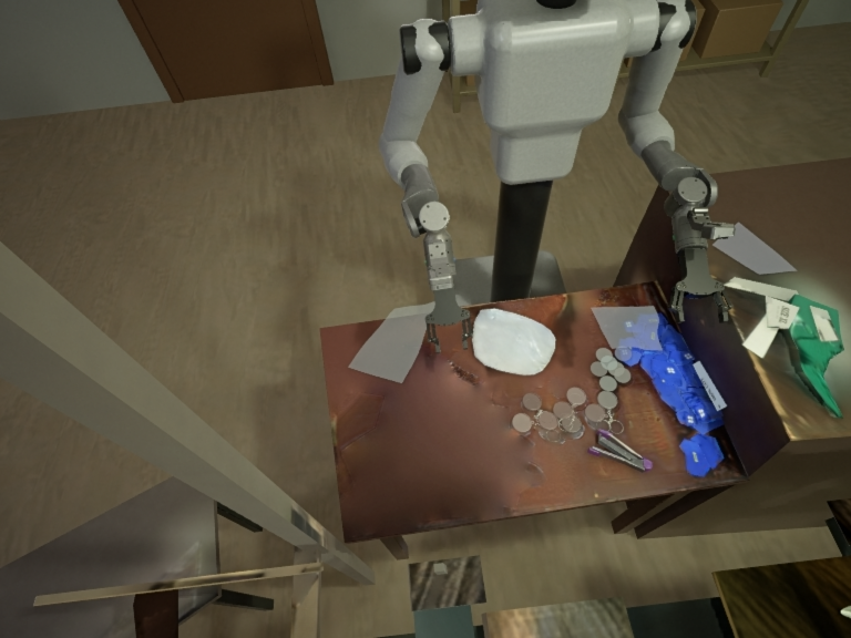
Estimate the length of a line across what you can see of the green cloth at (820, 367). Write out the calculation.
Real size ≈ 21.1 cm
Endpoints: (810, 300), (827, 410)
Size in the image = √((827 - 810)² + (410 - 300)²) = 111 px
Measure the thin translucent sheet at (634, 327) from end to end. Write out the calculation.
Real size ≈ 12.7 cm
Endpoints: (601, 329), (658, 327)
Size in the image = √((658 - 601)² + (329 - 327)²) = 57 px
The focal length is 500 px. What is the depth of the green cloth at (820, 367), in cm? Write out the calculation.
Distance from the camera = focal length · real size / size in the image = 500 · 21.1 / 111 = 95.0 cm
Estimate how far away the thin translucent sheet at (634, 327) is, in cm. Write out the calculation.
Distance from the camera = focal length · real size / size in the image = 500 · 12.7 / 57 = 111.4 cm
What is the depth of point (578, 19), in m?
0.861
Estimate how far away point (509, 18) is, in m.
0.865
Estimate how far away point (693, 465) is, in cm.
100.4
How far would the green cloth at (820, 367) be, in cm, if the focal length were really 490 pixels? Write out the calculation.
Distance from the camera = focal length · real size / size in the image = 490 · 21.1 / 111 = 93.1 cm
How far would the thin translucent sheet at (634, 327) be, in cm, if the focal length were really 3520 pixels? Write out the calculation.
Distance from the camera = focal length · real size / size in the image = 3520 · 12.7 / 57 = 784.3 cm
